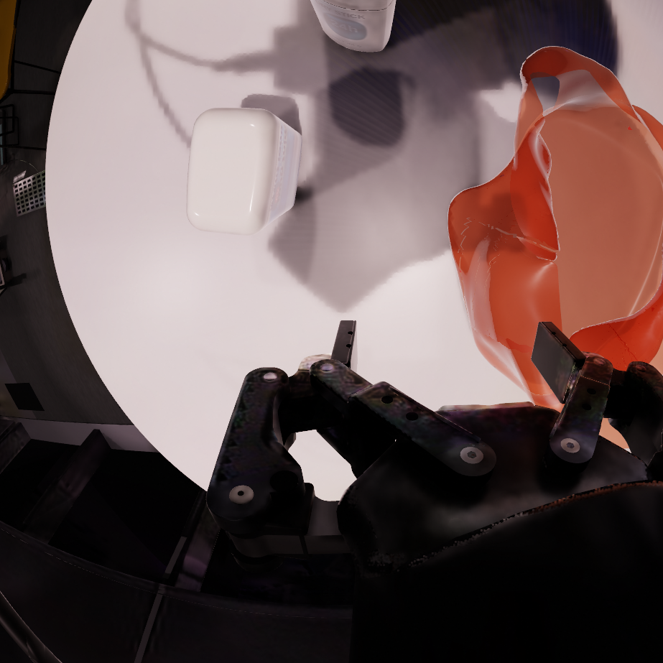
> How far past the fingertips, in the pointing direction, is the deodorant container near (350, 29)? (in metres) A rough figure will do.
about 0.05 m
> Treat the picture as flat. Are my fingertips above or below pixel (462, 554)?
above
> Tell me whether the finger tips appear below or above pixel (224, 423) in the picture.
above
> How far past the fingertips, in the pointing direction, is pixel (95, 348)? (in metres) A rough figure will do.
about 0.09 m
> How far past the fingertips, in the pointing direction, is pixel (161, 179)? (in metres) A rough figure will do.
about 0.09 m
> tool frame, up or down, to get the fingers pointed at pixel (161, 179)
up
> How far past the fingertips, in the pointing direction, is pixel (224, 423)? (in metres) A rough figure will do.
about 0.09 m
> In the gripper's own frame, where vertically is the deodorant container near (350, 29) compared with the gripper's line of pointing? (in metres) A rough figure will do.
up: 0.16 m
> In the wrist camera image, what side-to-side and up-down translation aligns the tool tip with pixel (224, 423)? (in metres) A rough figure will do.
left: 0.18 m, down: 0.16 m
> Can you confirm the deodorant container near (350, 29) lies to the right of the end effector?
no
